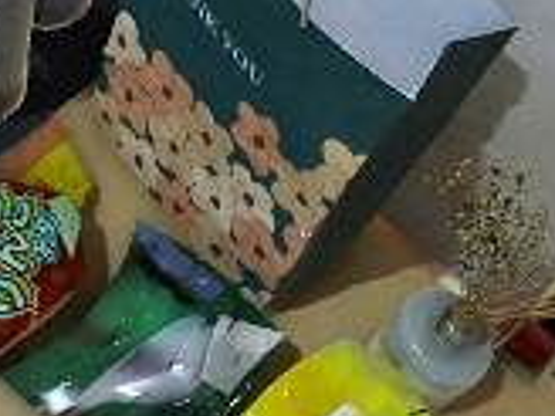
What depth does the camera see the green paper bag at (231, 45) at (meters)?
0.616 metres
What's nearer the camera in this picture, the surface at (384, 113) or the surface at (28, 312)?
the surface at (384, 113)
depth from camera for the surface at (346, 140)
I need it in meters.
0.585 metres
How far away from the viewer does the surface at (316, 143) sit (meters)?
0.603 metres
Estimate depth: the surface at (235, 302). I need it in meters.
0.690 metres
